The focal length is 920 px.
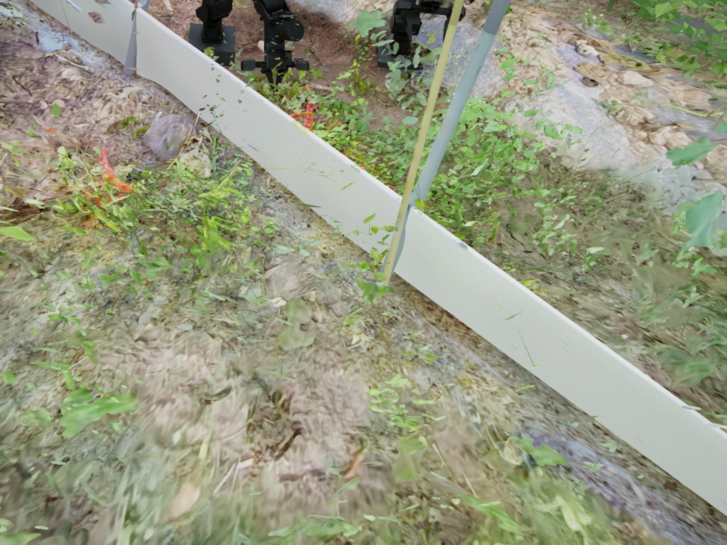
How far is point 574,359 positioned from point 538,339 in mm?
92

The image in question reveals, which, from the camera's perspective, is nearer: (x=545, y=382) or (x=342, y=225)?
(x=545, y=382)

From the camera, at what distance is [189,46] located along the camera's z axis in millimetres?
2443

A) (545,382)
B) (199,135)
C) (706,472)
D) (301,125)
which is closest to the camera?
(706,472)

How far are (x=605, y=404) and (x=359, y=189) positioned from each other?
76.6 centimetres

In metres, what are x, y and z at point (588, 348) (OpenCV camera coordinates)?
(0.485, 0.163, 1.975)

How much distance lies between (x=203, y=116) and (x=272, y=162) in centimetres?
27.5

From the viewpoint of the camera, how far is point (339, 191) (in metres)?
2.29

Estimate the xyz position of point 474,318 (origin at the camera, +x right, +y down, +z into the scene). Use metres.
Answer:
(0.263, 0.108, 2.174)

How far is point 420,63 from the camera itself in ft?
9.34

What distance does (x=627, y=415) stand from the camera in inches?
78.33

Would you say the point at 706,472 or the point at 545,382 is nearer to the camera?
the point at 706,472

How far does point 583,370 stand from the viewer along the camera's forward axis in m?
2.02

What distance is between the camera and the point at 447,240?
2.11 metres

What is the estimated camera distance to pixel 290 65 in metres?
2.54

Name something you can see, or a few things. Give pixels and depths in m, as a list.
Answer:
- grey post [130, 62]: 2.628 m
- wooden stake [407, 201]: 2.126 m
- long off-white board [613, 380]: 1.969 m

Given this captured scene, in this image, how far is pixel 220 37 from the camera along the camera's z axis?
2.77 metres

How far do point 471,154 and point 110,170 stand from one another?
93.8 cm
